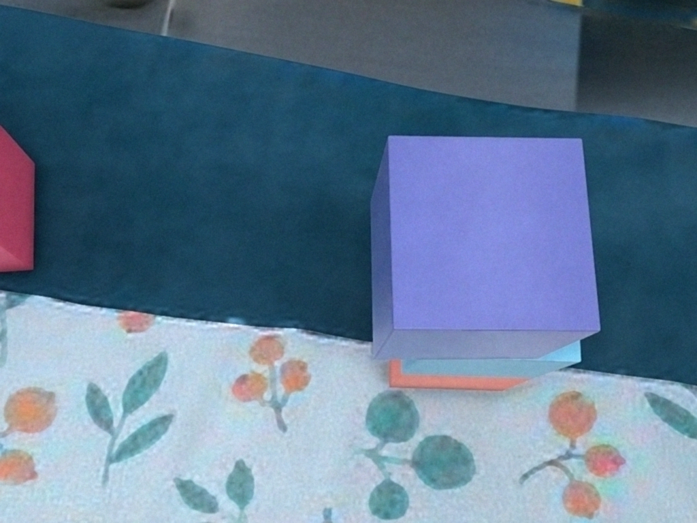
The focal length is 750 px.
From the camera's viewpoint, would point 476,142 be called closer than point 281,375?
Yes

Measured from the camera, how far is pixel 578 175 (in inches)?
10.53

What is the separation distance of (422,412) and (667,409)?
0.497 feet

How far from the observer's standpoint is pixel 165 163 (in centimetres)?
48.3

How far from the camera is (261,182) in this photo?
0.48 m

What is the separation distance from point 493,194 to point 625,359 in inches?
9.89

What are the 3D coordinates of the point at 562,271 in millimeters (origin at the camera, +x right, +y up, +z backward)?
(74, -3, -258)

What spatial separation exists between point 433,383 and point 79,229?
0.24 m

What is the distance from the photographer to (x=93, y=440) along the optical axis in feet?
1.43

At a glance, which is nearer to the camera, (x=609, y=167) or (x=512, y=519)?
(x=512, y=519)

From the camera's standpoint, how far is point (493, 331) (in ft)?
0.83

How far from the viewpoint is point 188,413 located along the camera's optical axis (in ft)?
1.45

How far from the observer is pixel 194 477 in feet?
1.42

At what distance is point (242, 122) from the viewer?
494mm

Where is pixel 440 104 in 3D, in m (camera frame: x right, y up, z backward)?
(0.062, 0.106, -0.506)

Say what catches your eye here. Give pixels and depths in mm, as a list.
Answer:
- purple cube (442, 242): 258 mm

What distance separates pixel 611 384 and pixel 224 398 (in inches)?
9.31

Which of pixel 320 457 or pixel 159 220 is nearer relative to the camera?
pixel 320 457
